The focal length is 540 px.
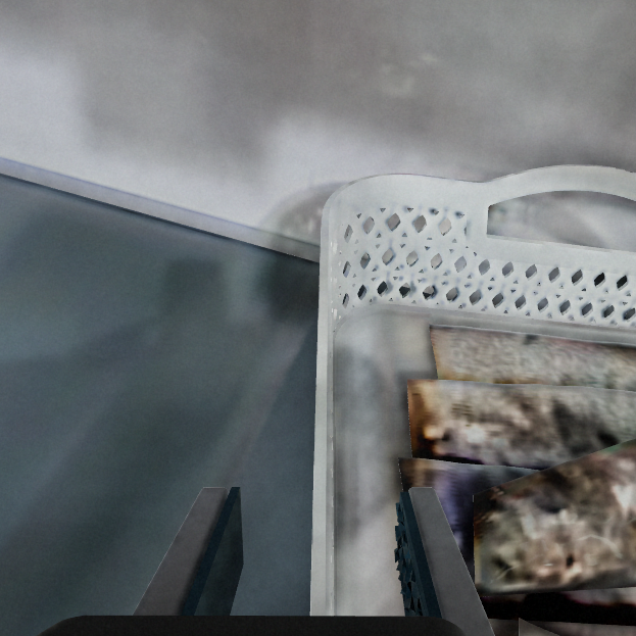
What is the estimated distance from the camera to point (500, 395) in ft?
0.75

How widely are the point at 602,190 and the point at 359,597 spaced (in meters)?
0.21

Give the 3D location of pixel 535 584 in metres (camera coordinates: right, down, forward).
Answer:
(0.066, 0.081, 0.159)

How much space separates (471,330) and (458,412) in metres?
0.06

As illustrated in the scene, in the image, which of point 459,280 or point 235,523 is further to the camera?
point 459,280

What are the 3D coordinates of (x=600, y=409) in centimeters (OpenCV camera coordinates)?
(12.2, 4.0, 22.8)

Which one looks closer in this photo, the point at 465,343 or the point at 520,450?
the point at 520,450

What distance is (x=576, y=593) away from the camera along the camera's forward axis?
0.549ft

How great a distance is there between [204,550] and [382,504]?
106 mm

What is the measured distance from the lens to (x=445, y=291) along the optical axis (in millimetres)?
275

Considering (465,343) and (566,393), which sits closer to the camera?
(566,393)

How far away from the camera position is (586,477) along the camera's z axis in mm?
175

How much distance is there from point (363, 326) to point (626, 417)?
123 millimetres

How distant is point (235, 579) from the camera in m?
0.12

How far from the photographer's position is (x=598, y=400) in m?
0.23

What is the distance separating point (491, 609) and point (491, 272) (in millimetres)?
160

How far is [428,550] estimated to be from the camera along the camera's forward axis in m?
0.10

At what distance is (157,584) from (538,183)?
230 mm

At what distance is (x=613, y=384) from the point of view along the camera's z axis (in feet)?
0.81

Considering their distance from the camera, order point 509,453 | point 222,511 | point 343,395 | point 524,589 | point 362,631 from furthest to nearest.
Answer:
point 343,395
point 509,453
point 524,589
point 222,511
point 362,631

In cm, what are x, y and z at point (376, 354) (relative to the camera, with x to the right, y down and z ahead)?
(2.8, 1.7, 25.4)

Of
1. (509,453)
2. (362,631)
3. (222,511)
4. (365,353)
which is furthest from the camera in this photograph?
(365,353)

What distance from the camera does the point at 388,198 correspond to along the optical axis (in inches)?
9.77
